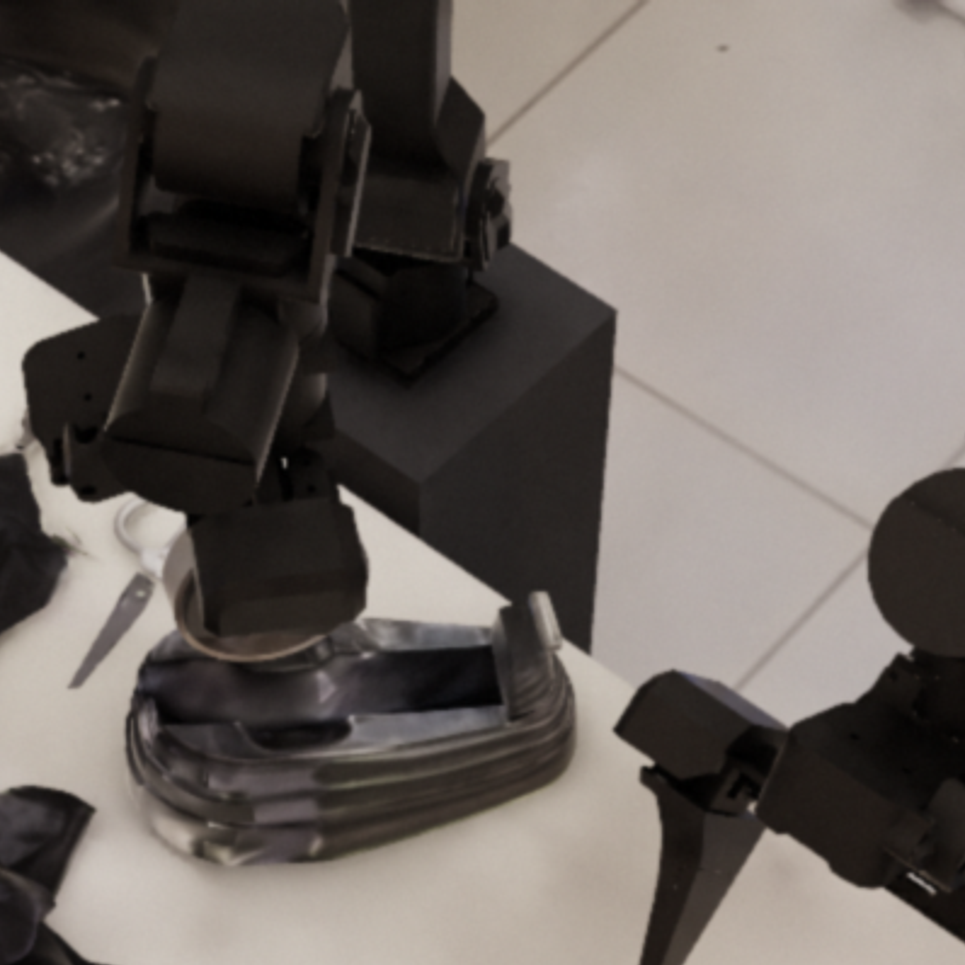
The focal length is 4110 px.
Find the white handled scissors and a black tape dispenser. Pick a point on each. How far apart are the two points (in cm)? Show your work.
White handled scissors: pixel (115, 621), depth ≈ 180.7 cm
Black tape dispenser: pixel (355, 709), depth ≈ 175.7 cm
Difference in the image plane ≈ 11.0 cm
Depth difference = 180.7 - 175.7 = 5.0 cm
Total distance = √(difference in the image plane² + depth difference²) = √(11.0² + 5.0²) = 12.1 cm
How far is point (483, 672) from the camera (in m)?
1.759
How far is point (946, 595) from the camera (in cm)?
121.8
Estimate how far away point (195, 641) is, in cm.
166.6
